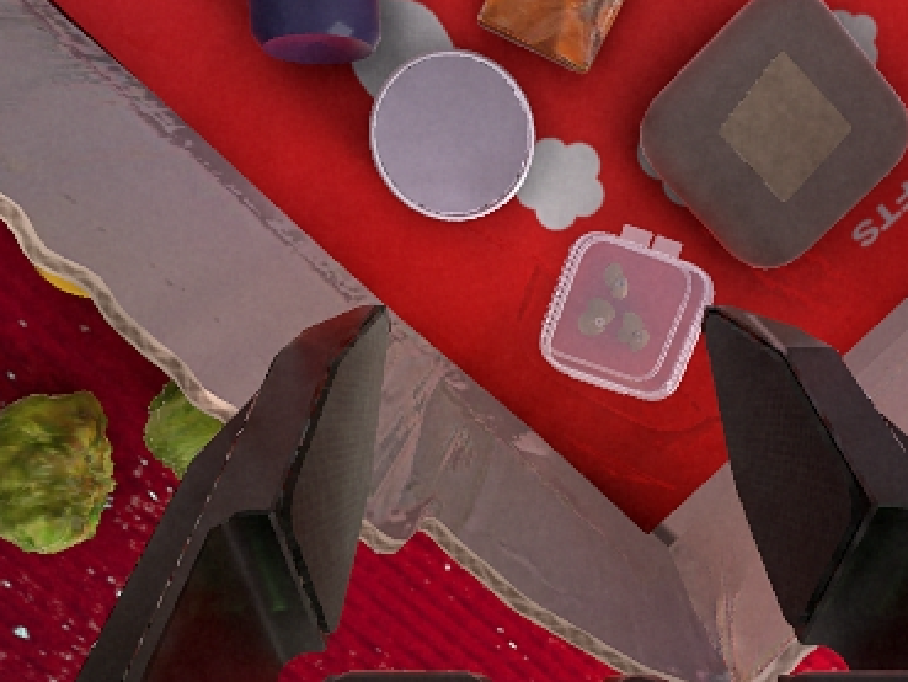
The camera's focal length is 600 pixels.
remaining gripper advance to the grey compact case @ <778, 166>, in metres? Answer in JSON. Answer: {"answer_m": 0.039}
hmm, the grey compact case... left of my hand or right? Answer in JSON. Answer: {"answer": "right"}
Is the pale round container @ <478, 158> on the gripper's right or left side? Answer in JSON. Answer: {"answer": "left"}
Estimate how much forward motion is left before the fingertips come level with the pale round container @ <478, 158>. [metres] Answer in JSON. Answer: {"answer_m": 0.044}
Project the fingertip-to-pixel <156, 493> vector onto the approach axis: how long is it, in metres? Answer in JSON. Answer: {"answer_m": 0.020}
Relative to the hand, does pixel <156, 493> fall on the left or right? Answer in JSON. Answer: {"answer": "left"}
